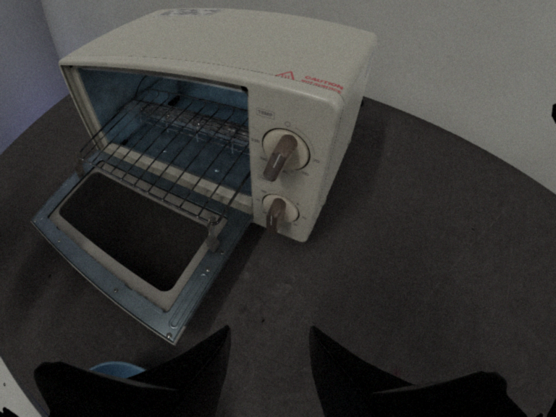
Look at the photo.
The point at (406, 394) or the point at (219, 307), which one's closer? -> point at (406, 394)
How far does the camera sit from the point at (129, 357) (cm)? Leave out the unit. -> 22.5
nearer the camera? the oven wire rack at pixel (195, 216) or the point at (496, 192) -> oven wire rack at pixel (195, 216)
